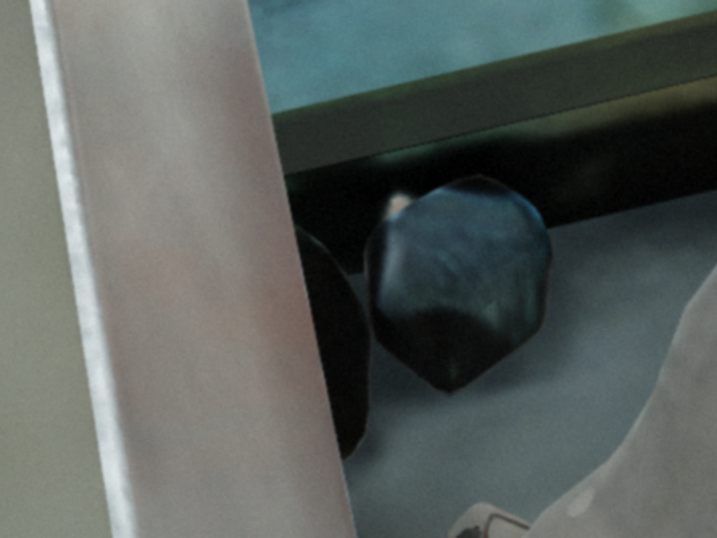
pixel 442,202 depth estimate = 95.4 cm
distance camera to pixel 123,95 = 41.3 cm
pixel 292,351 observed depth = 42.8 cm
direct distance pixel 221,263–pixel 442,202 = 53.7 cm
